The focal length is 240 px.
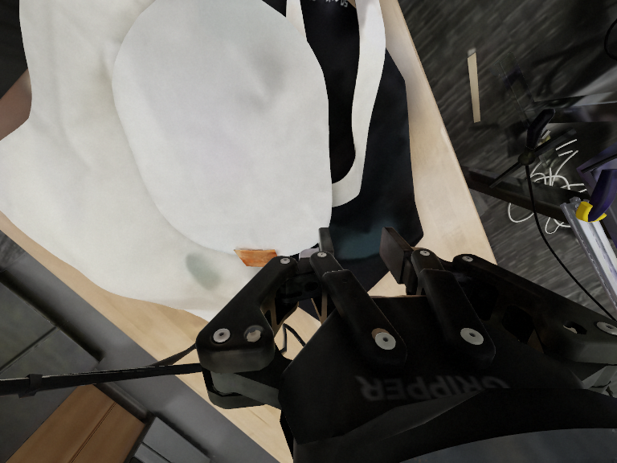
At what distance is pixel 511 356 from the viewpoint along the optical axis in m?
0.069

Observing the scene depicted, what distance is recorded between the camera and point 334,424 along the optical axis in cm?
5.3

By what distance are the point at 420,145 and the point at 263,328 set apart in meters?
0.294

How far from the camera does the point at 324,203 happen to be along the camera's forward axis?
0.268m

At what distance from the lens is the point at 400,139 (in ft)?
0.890

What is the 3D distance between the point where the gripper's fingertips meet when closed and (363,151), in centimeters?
13.6

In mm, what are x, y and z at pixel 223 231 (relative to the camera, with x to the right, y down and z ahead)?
(-103, 0, 291)

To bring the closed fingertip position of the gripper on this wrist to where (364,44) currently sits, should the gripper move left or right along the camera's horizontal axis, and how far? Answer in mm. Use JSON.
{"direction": "right", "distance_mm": 20}

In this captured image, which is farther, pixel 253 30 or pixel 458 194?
pixel 458 194

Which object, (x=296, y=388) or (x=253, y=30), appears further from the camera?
(x=253, y=30)

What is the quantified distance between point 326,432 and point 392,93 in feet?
0.946

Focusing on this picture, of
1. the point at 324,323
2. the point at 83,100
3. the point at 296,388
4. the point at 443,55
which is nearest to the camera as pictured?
the point at 296,388

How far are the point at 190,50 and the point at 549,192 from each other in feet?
3.126

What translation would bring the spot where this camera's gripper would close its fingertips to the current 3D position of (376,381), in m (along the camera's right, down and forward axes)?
(-0.014, 0.034, -0.106)

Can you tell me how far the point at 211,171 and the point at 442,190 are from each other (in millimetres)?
280

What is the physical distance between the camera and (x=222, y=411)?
512 mm

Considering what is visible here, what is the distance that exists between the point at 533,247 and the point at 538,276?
218mm

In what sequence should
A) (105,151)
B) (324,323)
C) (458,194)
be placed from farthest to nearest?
(458,194)
(105,151)
(324,323)

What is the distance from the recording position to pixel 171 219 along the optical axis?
0.913 ft

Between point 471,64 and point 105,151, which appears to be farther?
point 471,64

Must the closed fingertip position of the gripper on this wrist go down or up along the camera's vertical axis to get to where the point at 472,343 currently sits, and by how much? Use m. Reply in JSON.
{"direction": "down", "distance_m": 0.025}

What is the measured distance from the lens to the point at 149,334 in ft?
1.410

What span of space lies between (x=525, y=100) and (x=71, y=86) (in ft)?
5.070

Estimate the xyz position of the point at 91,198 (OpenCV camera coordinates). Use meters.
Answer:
(-0.243, -0.037, 0.267)

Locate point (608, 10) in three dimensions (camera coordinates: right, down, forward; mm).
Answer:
(1268, -936, 1010)

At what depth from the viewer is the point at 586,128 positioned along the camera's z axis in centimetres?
118.1

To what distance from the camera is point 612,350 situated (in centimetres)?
7.1
